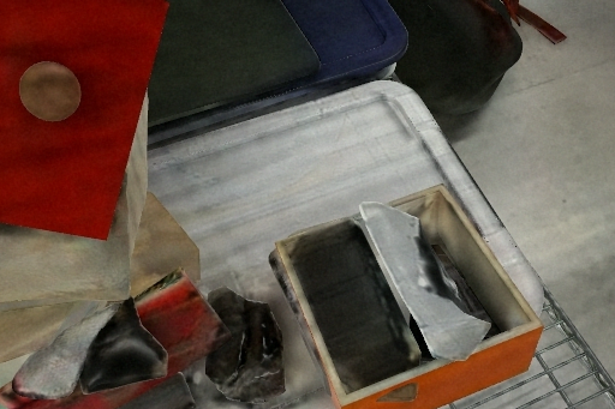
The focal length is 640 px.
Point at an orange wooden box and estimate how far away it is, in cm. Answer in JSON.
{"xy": [489, 361], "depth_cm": 39.9}
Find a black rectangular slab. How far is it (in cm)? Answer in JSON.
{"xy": [351, 335], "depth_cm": 39.7}
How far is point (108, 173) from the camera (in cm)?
29.5
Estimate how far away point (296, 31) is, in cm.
59.3
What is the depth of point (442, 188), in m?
0.465
